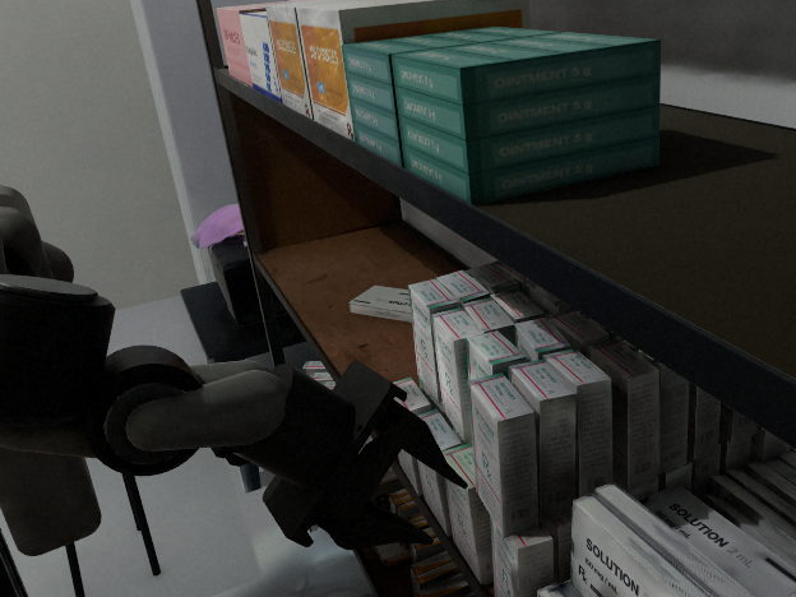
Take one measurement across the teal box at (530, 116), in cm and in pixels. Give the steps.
True span ≈ 19.8 cm
Endpoints: (400, 133), (659, 100)
Span in pixels = √((659 − 400)² + (133 − 100)²) = 261 px
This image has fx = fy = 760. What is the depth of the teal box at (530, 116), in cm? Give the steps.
Depth = focal length × true span / span in pixels = 760 × 19.8 / 261 = 57.7 cm
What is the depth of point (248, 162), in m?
1.542
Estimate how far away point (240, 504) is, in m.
1.984
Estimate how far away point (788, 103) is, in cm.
67.1
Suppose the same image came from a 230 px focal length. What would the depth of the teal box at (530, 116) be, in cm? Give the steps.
Depth = focal length × true span / span in pixels = 230 × 19.8 / 261 = 17.4 cm
